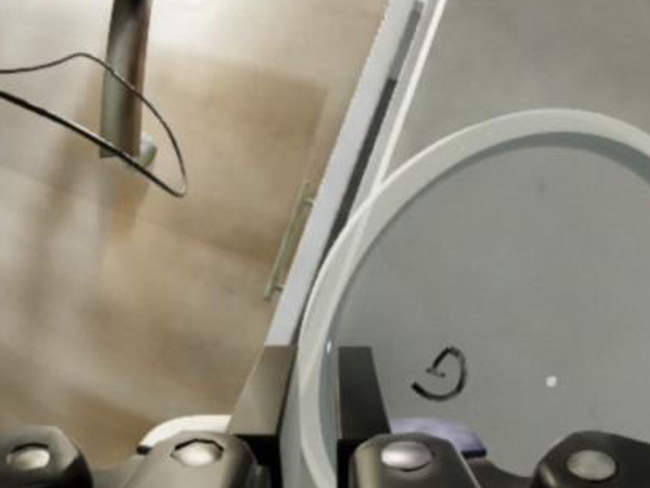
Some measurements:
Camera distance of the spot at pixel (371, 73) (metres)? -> 0.296 m
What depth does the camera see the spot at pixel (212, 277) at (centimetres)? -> 71.5 cm
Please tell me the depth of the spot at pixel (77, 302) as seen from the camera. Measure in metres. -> 0.735 m
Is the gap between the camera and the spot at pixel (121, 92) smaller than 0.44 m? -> Nope
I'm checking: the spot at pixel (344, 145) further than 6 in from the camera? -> Yep
